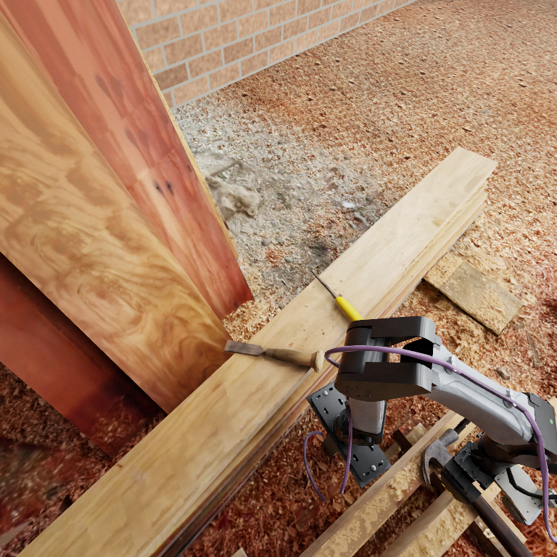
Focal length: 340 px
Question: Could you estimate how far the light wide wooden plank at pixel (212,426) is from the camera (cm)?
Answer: 73.1 cm

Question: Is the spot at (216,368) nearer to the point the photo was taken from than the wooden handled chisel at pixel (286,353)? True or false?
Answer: False

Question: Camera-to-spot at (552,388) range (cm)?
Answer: 102.8 cm

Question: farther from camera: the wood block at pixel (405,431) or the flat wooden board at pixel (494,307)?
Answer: The flat wooden board

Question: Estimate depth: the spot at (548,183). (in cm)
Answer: 159.0 cm

